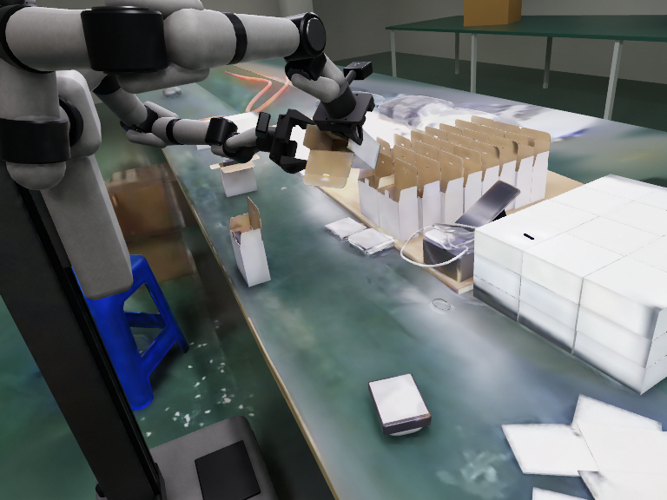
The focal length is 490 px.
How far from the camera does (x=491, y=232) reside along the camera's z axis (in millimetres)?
895

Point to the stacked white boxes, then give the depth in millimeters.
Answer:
(573, 335), 792 millimeters

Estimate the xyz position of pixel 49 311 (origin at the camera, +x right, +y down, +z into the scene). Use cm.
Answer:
(-55.9, 12.0, 96.3)

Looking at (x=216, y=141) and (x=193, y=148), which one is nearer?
(x=216, y=141)

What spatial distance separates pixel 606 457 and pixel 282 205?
3.610ft

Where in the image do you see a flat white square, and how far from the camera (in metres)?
(561,442), 0.662 metres

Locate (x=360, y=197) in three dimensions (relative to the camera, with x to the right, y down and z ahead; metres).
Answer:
(0.074, -0.143, 1.333)

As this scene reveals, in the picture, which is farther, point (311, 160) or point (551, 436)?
point (311, 160)

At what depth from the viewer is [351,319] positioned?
0.964 meters

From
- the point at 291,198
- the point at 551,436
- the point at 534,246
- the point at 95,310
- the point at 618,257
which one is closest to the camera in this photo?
the point at 551,436

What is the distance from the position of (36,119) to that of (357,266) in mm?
688

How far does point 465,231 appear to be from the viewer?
107.8cm

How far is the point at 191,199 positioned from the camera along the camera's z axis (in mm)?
1656

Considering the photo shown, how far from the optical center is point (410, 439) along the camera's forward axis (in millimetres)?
697

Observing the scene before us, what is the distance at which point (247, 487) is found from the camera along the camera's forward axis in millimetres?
1350

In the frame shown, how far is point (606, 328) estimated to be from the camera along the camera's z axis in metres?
0.732

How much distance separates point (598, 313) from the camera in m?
0.735

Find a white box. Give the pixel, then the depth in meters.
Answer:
(562, 261), 0.782 meters

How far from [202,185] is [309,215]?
21.46 inches

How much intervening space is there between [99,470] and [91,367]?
0.295 meters
